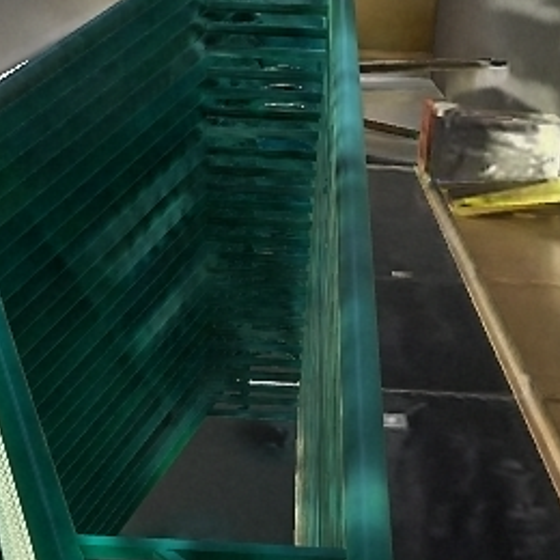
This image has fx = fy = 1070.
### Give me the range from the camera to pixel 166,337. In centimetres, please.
Maybe 49.7 cm.

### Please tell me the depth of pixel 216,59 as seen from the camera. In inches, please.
The camera is 18.0 in from pixel 216,59.

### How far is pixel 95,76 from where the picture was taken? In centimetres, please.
Around 37.3 cm.

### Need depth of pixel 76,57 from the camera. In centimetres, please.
The depth is 35.4 cm.

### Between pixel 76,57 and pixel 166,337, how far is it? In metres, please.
About 0.175 m, straight-line.

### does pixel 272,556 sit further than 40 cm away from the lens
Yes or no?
no

